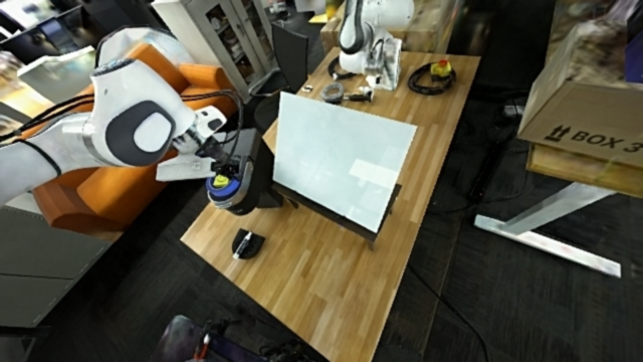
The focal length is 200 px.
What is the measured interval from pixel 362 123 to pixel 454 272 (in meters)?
1.267

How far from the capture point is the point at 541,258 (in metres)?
1.205

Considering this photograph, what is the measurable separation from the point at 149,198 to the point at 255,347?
1572 millimetres

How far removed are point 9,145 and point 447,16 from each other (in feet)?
5.749

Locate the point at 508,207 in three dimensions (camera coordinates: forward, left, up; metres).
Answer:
(1.377, -1.263, -0.179)

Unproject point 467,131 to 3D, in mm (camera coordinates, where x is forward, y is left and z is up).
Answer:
(1728, -1237, 421)

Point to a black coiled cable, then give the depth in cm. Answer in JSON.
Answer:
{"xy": [349, 74], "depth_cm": 126.0}

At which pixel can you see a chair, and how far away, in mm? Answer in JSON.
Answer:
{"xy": [291, 63], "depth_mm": 1451}

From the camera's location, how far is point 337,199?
60.9 cm

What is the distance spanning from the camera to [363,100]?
43.98 inches

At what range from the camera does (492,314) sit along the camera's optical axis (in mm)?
1132

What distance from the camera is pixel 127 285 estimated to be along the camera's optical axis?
1727 mm

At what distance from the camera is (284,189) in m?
0.718

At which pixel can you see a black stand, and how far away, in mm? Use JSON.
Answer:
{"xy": [286, 193], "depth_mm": 708}

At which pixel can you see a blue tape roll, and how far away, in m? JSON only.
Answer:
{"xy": [210, 186], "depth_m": 0.615}

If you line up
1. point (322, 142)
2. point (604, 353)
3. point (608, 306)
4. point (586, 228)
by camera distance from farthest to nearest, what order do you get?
point (586, 228) → point (608, 306) → point (604, 353) → point (322, 142)

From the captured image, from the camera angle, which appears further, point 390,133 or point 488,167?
point 488,167

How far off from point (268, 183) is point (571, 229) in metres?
1.803

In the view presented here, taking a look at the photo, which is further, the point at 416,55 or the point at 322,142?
the point at 416,55

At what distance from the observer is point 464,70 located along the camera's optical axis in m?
1.079

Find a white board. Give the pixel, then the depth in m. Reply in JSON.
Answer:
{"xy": [360, 165], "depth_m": 0.539}

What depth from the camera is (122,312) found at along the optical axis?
5.306 feet
